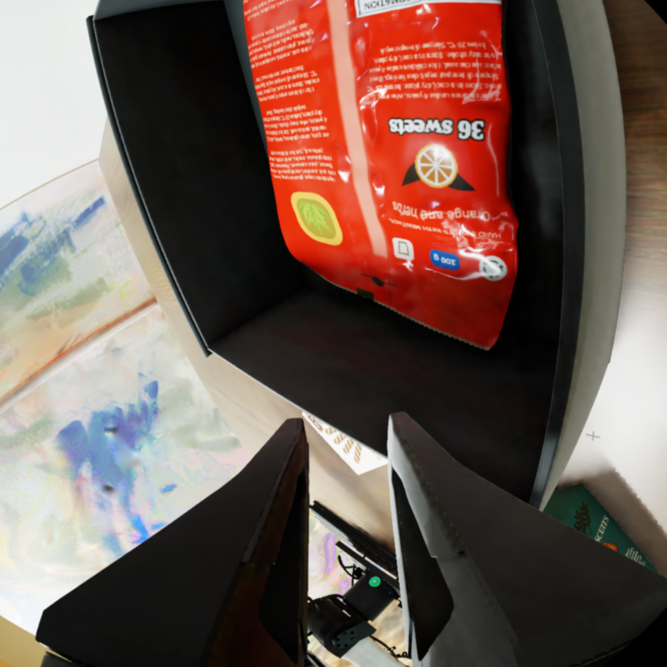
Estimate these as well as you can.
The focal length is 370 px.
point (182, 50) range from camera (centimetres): 13.9
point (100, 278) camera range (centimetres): 83.6
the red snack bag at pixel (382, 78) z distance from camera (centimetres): 8.4
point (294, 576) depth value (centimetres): 7.1
